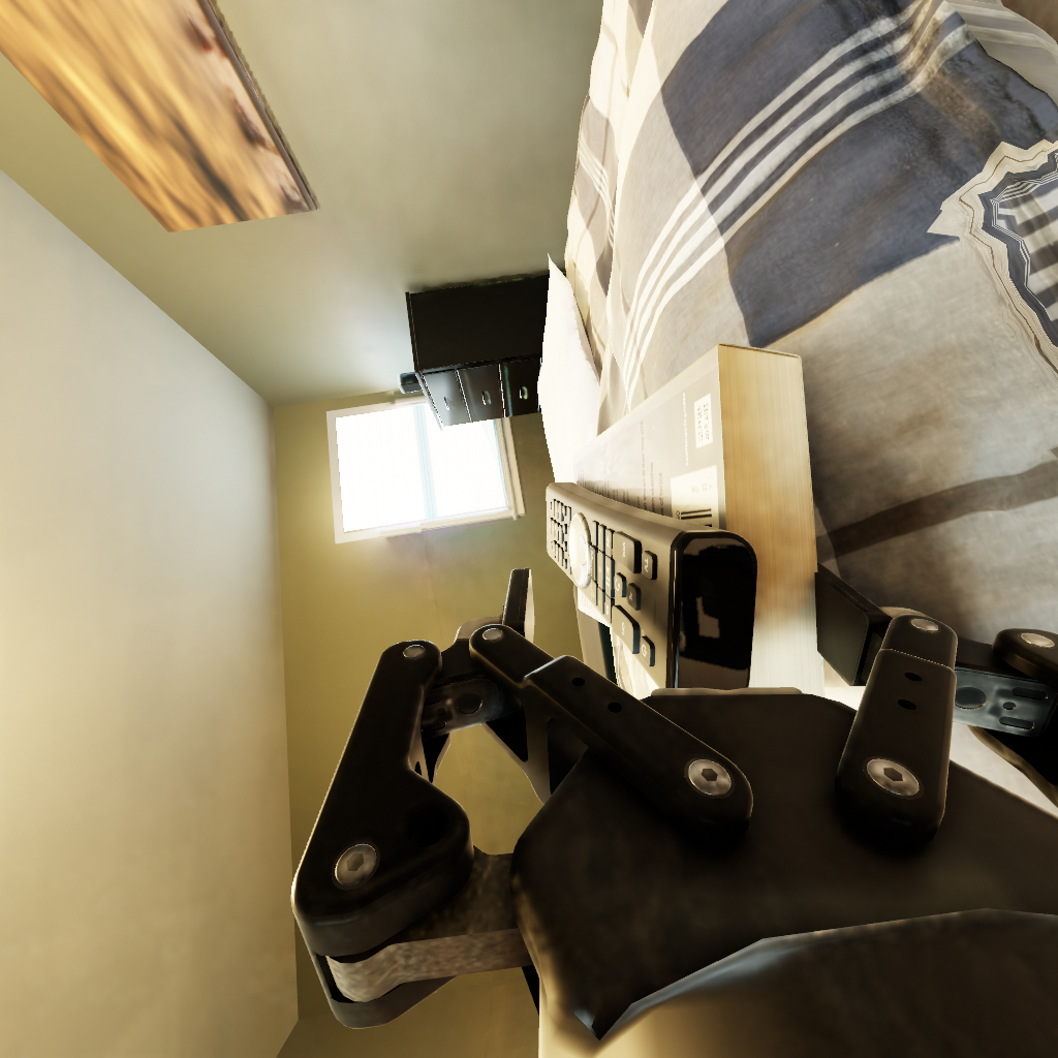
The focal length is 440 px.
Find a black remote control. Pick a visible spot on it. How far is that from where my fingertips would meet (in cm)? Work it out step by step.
Where the fingertips would meet: pixel (651, 571), depth ≈ 16.4 cm
Black remote control: pixel (638, 581), depth ≈ 14.0 cm
Ahead = object depth - fingertip depth = 14.0 - 16.4 = -2.4 cm
Right of the fingertips ≈ -1.0 cm
Down from the fingertips ≈ 0.1 cm
Distance = √(ahead² + right² + down²) = √((-2.4)² + (-1.0)² + 0.1²) = 2.6 cm
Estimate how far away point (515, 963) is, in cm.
6.2
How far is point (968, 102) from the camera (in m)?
0.14
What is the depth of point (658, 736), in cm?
7.2
